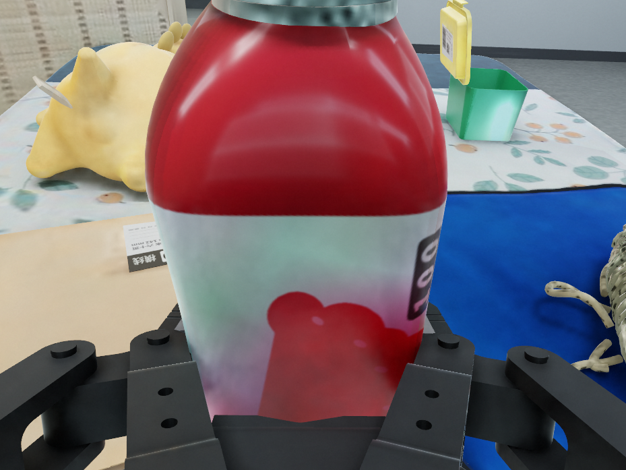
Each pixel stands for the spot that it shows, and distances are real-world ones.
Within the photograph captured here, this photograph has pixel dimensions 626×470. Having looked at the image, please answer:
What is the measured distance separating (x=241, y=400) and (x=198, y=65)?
0.08 m

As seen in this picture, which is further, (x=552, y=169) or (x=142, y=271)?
(x=552, y=169)

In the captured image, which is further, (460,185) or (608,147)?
(608,147)

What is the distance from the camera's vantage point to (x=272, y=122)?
0.259 ft

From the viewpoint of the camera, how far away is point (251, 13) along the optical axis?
0.08 m

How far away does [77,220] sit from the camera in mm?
389

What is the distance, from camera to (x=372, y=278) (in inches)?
3.73

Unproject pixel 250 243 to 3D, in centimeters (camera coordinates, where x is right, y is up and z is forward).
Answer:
(-1.1, -0.2, 9.0)

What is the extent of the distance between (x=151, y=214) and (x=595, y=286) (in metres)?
0.33

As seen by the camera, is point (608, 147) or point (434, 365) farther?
point (608, 147)

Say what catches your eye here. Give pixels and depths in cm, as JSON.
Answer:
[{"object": "box", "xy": [470, 101], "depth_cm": 52.3}]

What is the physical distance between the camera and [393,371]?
0.11 meters

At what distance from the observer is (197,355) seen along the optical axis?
0.11 metres

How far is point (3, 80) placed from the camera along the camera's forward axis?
784mm

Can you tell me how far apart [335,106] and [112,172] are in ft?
1.24

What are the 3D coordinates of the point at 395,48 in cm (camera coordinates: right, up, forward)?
(1.4, 3.2, 8.4)

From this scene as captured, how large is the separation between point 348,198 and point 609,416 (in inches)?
2.40

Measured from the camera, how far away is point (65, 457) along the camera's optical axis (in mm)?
103
